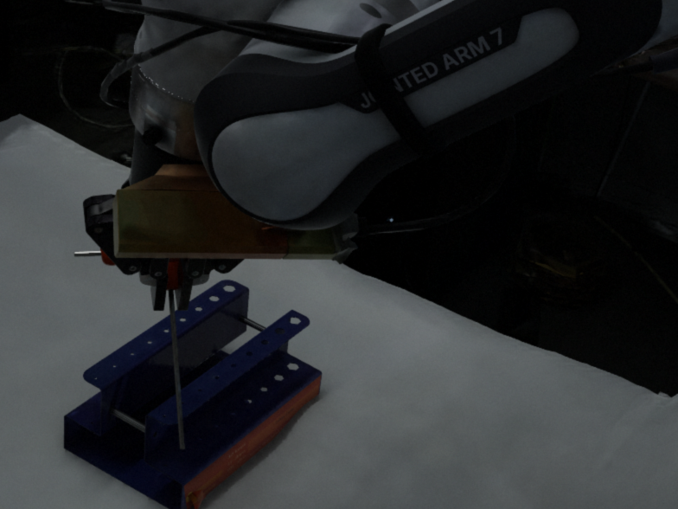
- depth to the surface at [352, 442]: 115.9 centimeters
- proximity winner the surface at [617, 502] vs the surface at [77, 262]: the surface at [617, 502]
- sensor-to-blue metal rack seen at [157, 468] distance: 107.5 centimeters
